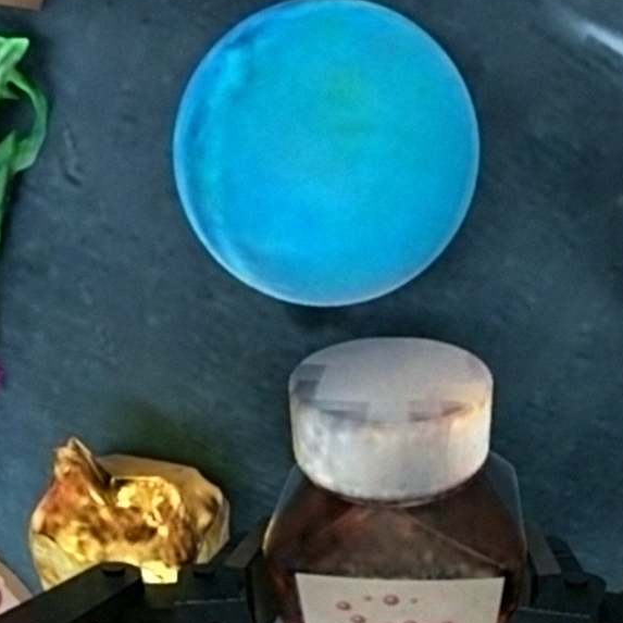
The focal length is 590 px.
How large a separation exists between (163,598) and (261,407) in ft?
0.264

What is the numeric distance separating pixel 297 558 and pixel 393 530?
22 millimetres

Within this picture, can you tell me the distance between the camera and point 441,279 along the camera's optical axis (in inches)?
6.23

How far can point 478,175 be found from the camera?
146mm

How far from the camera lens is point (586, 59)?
12.9cm

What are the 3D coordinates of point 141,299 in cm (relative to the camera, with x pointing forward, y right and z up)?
(17.8, -5.3, 0.3)

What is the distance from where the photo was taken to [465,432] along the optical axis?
107 millimetres

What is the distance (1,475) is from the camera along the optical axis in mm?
225

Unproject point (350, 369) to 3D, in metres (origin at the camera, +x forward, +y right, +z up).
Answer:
(0.125, 0.008, -0.012)

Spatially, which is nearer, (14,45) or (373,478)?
(373,478)

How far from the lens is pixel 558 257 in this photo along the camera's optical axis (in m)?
0.150

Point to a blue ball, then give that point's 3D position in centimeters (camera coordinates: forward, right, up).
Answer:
[373,126], at (9.0, 0.9, 2.9)

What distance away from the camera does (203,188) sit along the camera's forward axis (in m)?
0.101

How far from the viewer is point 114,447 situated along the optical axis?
203 millimetres

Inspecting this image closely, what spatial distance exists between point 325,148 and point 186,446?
0.135 meters

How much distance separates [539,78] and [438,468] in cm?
9.9

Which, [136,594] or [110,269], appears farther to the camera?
[110,269]
